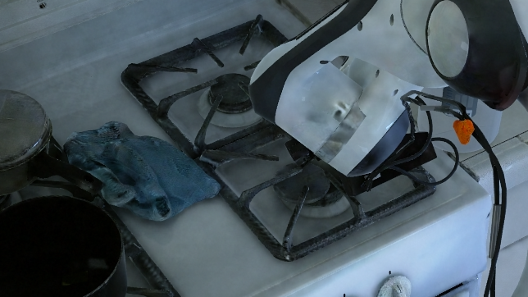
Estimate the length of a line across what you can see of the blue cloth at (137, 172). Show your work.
Physical size ≈ 20.2 cm
Edges: (66, 141), (201, 200)
Size in pixels = √((201 − 66)² + (200 − 141)²) = 147 px
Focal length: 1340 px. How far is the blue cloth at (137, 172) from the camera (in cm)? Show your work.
Depth = focal length × physical size ÷ size in pixels = 1340 × 20.2 ÷ 147 = 184.1 cm
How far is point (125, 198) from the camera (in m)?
1.77
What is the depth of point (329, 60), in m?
1.45
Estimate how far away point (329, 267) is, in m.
1.73
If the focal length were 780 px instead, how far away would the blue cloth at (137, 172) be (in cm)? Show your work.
Depth = focal length × physical size ÷ size in pixels = 780 × 20.2 ÷ 147 = 107.2 cm
